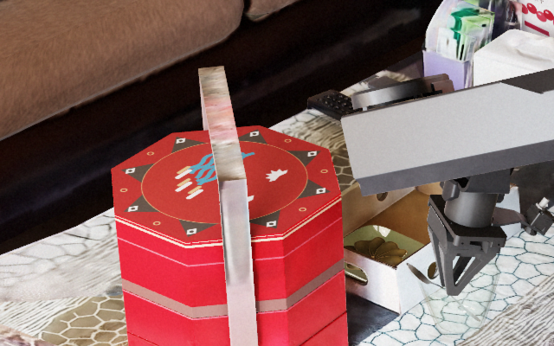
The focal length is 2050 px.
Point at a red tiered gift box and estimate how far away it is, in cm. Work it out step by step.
Position in the image: (205, 206)
Edges: (114, 213), (341, 203)
Size in the image = sqrt((341 - 114)^2 + (213 - 203)^2) = 227 px
Real size: about 25.7 cm
Depth = focal length * real size / size in the image = 2050 * 25.7 / 227 = 232.1 cm
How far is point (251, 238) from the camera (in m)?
2.256
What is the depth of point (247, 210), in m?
2.226
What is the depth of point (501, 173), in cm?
232.6
